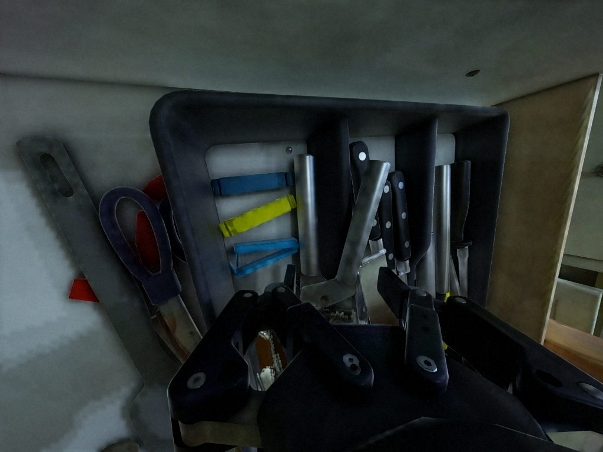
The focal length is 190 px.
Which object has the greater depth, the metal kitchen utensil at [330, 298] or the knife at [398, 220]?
That's the knife.
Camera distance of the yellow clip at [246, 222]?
Close to 15.1 centimeters.
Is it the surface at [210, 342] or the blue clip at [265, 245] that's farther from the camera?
Probably the blue clip at [265, 245].
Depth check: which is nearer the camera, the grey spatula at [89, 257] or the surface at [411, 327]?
The closer one is the surface at [411, 327].
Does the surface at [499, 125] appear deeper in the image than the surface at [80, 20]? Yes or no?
Yes.
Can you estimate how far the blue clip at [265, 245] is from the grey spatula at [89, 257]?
roughly 11.0 centimeters
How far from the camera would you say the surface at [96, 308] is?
The depth is 13.2 centimeters.
